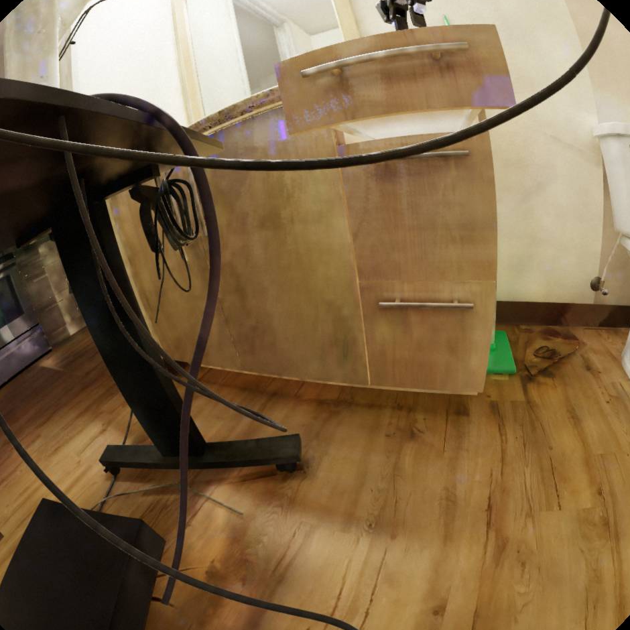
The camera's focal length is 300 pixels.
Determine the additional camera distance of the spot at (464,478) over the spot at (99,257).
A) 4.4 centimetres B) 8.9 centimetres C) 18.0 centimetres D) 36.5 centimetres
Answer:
D) 36.5 centimetres
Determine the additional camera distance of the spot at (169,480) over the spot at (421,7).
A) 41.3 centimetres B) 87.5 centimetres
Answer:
A) 41.3 centimetres
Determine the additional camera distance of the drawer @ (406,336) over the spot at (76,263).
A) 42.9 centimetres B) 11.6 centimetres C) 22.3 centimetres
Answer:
C) 22.3 centimetres
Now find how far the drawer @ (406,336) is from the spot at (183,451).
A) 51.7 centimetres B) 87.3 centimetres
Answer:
A) 51.7 centimetres
